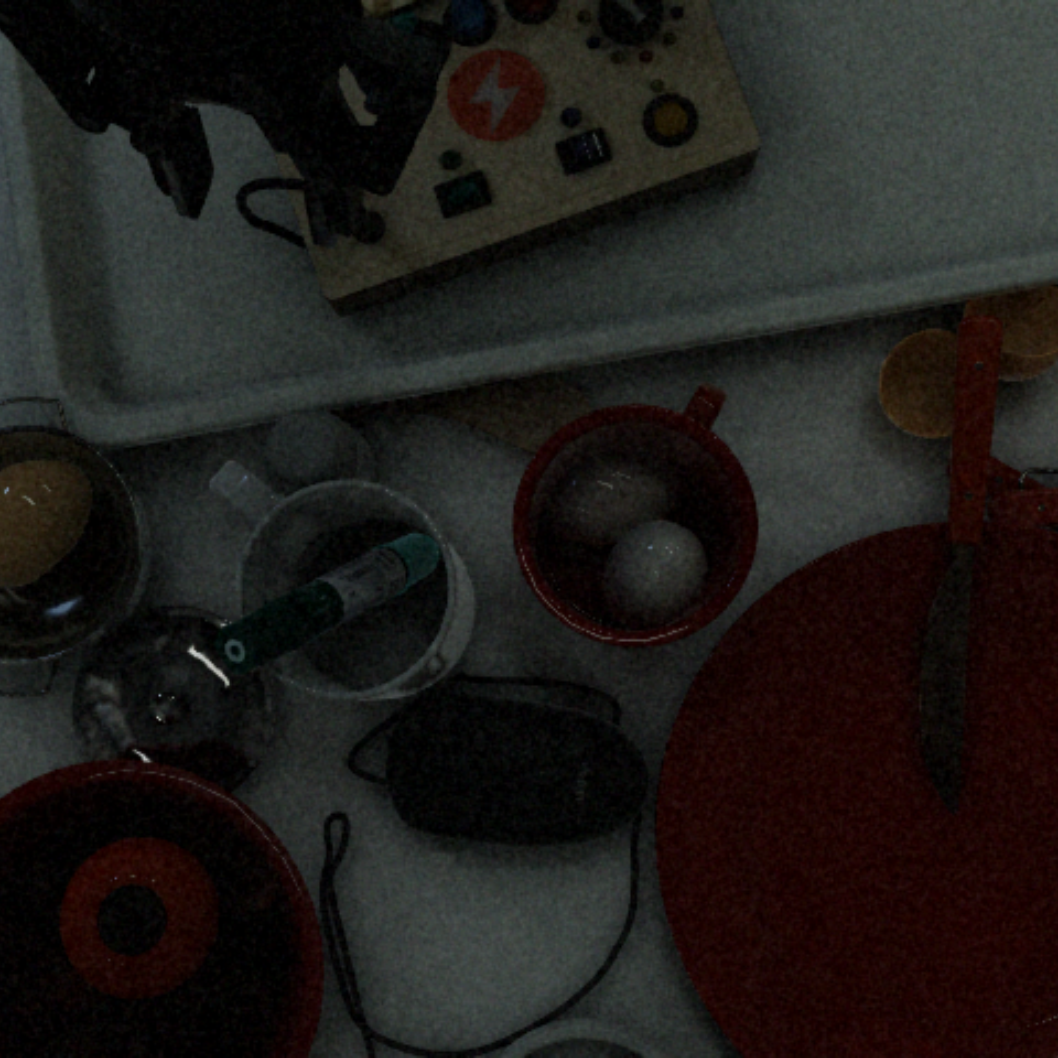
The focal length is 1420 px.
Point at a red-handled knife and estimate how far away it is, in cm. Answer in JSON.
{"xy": [944, 675], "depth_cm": 58.3}
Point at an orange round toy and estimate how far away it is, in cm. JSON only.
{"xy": [153, 946], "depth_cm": 55.0}
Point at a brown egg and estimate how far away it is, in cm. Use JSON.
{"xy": [3, 514], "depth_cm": 57.5}
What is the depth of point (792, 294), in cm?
59.7
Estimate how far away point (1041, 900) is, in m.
0.58
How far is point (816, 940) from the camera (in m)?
0.58
